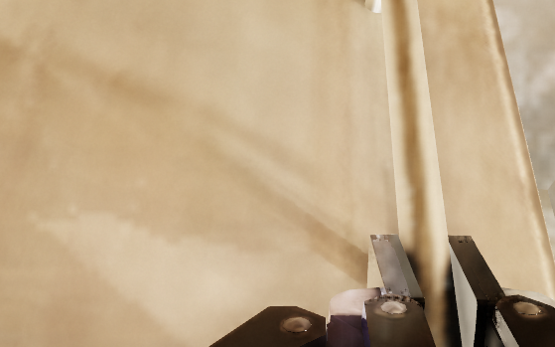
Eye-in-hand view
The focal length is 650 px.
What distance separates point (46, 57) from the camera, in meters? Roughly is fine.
0.23 meters.
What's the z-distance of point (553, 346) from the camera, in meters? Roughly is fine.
0.11 meters.
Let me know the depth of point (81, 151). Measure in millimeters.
205 millimeters.
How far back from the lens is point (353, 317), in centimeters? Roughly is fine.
13 centimeters.
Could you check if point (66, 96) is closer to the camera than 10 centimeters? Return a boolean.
False
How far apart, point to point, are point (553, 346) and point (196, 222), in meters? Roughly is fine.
0.11 meters.
